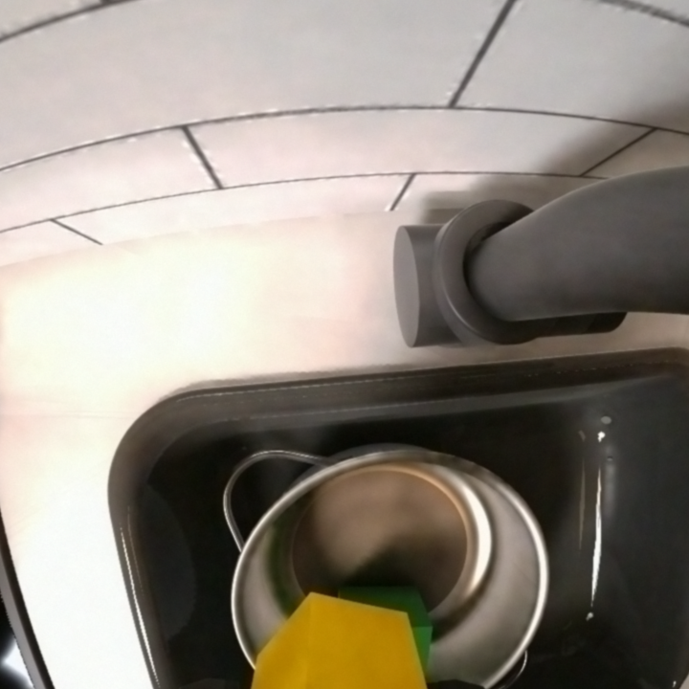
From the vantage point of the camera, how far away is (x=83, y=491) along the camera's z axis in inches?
5.86

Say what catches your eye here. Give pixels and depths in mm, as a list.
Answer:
- silver pot (415, 532): 211 mm
- faucet (434, 273): 109 mm

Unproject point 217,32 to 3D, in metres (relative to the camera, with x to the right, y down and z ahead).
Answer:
(-0.016, -0.041, 0.054)

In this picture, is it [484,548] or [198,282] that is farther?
[484,548]

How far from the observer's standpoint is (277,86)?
0.234 ft

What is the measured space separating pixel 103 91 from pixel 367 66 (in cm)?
4.1

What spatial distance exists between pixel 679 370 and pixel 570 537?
107 mm

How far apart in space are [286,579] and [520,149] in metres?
0.198

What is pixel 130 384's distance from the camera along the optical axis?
150mm

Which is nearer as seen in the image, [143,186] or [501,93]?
[501,93]

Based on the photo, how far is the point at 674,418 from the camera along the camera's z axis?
0.174 m

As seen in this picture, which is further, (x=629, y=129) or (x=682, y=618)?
(x=682, y=618)

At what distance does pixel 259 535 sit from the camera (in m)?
0.158

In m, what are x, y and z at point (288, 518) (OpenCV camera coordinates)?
(-0.025, 0.077, 0.208)

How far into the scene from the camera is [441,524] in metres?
0.212

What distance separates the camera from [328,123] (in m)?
0.088

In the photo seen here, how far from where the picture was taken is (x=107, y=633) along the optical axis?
14.8 centimetres

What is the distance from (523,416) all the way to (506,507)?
0.161ft
